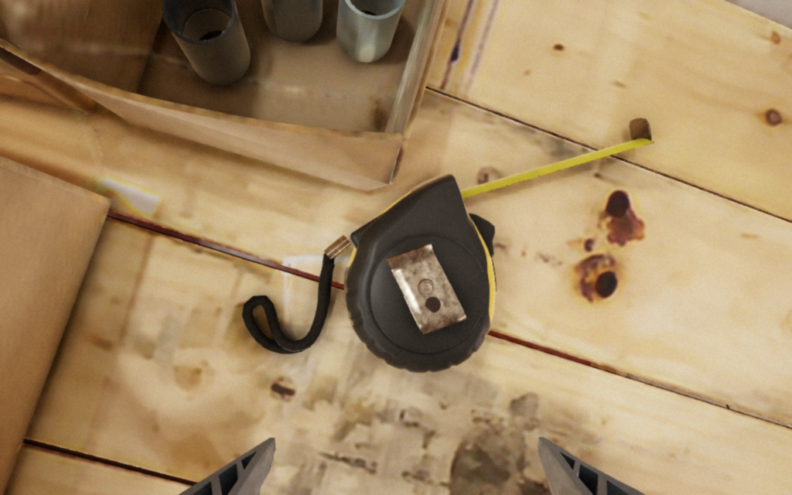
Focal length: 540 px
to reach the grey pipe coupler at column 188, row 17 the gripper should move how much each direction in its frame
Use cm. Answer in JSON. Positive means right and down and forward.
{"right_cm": -9.3, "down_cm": -12.8, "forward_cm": 11.8}

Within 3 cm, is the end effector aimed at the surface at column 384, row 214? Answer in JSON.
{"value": false}

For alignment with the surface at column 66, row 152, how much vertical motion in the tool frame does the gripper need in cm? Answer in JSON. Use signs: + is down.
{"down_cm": -7.0}

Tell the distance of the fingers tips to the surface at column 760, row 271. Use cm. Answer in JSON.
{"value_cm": 25.1}

